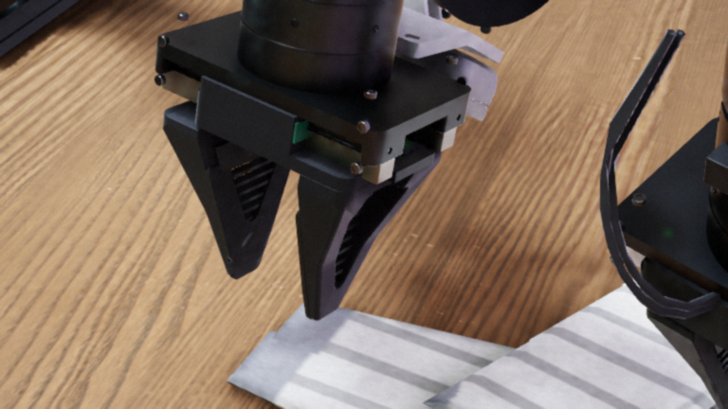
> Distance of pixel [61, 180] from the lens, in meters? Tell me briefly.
Close to 0.669 m.
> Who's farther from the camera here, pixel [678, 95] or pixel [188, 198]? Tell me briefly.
Looks like pixel [678, 95].
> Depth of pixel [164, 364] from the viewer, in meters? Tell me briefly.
0.557 m.
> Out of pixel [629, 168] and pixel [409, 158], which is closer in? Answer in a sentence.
That's pixel [409, 158].
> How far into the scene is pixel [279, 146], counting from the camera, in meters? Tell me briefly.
Roughly 0.467 m from the viewpoint.
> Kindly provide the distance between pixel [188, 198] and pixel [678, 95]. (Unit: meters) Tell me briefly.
0.325 m
